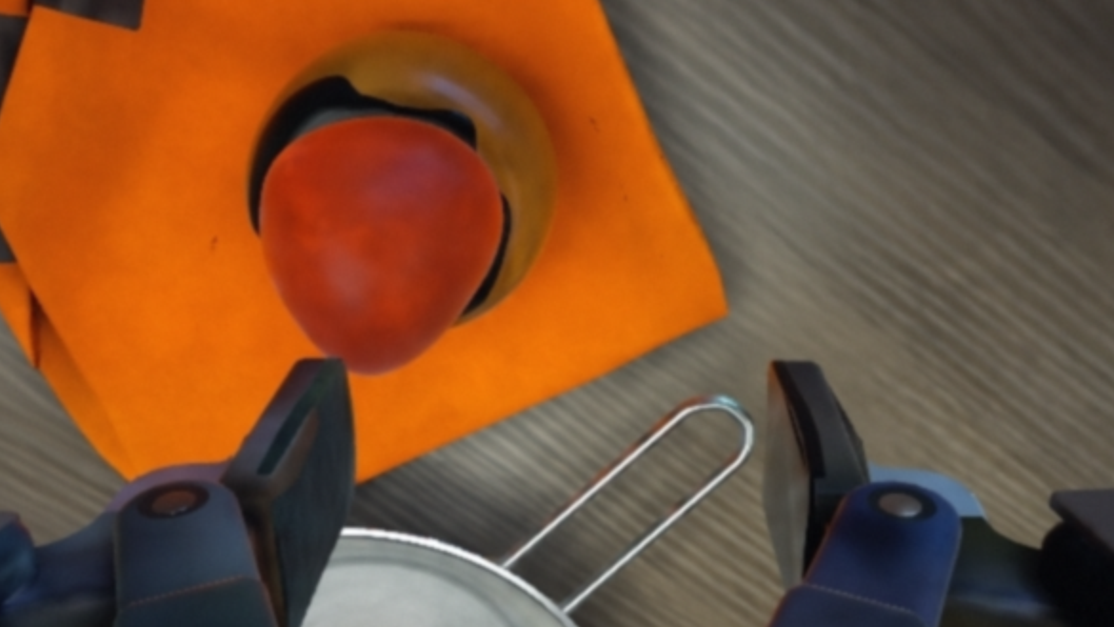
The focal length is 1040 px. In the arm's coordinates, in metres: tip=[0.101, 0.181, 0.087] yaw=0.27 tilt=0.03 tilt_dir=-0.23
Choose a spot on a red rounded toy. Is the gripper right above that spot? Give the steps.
Red rounded toy: pixel (347, 254)
Going straight down, the gripper lands at: (565, 237)
Offset right in the image ≈ -0.033 m
Offset up in the image ≈ 0.019 m
Image right, in the arm's axes = (cos(yaw), sin(yaw)) = (cos(0.27), sin(0.27)) = (0.964, 0.267)
Image up, in the arm's axes = (-sin(yaw), cos(yaw)) = (-0.267, 0.964)
Move = offset right * image right + offset up * image up = -0.033 * (0.964, 0.267) + 0.019 * (-0.267, 0.964) = (-0.037, 0.010) m
Goal = tip + move = (0.101, 0.181) + (-0.037, 0.010) = (0.064, 0.191) m
Distance to move = sqrt((-0.037)^2 + 0.010^2) = 0.038 m
Lined up (within 0.02 m)? 0.038 >= 0.02, so no
